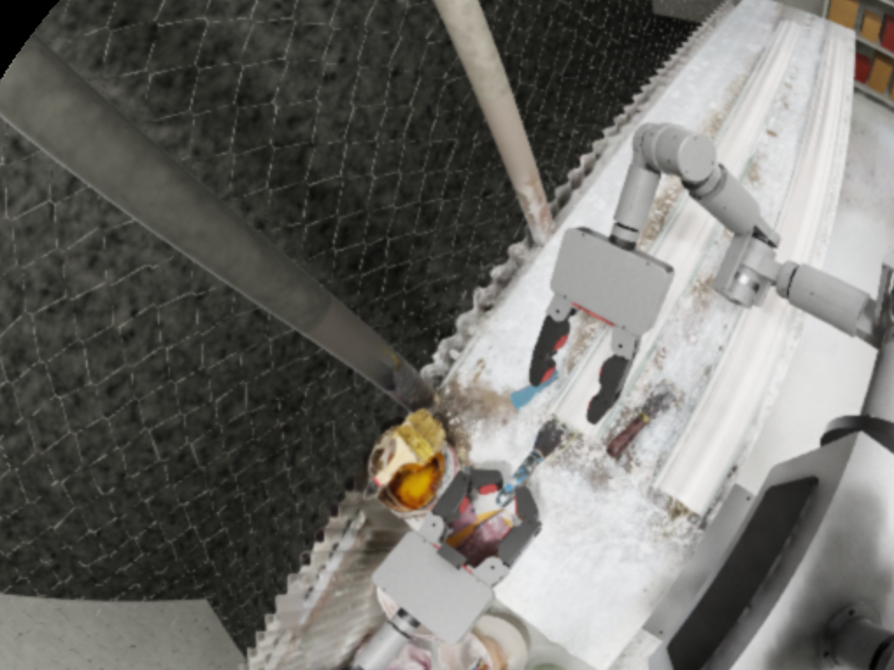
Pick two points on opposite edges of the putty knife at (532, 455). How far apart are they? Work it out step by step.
Actual span ~ 17.5 cm
Endpoints: (496, 499), (560, 424)
Span in pixels = sqrt((560 - 496)**2 + (499 - 424)**2) = 99 px
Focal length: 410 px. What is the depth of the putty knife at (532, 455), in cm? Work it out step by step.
Depth = focal length * actual span / span in pixels = 410 * 17.5 / 99 = 72.5 cm
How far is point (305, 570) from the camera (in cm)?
85.8
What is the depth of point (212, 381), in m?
1.508
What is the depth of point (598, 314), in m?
0.610
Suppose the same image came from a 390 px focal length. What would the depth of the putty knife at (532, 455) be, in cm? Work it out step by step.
Depth = focal length * actual span / span in pixels = 390 * 17.5 / 99 = 68.9 cm
